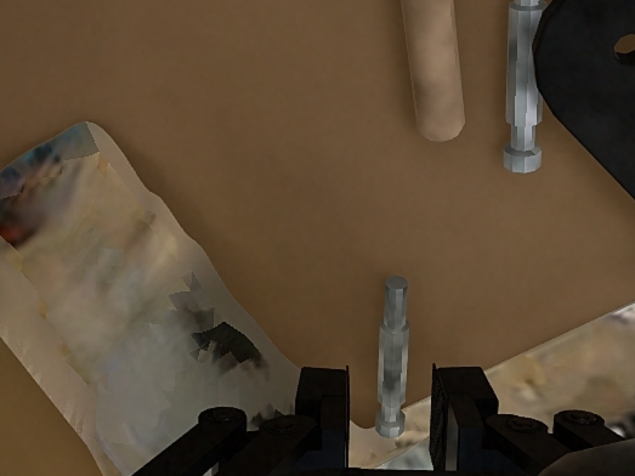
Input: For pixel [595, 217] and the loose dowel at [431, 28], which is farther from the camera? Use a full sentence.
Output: Comparing pixel [595, 217] with the loose dowel at [431, 28], the object at greater depth is pixel [595, 217].
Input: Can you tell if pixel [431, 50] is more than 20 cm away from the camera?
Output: no
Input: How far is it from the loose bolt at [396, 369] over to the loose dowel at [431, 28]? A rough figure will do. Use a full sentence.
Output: Taking depth into account, the loose bolt at [396, 369] and the loose dowel at [431, 28] are 7 cm apart.
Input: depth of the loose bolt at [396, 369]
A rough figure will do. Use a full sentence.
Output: Measured from the camera, the loose bolt at [396, 369] is 18 cm away.
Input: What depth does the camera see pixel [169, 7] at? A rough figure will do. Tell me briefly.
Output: In camera coordinates, pixel [169, 7] has a depth of 15 cm.
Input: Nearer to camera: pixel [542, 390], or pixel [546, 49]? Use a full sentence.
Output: From the camera's viewpoint, the closer of pixel [542, 390] and pixel [546, 49] is pixel [546, 49].
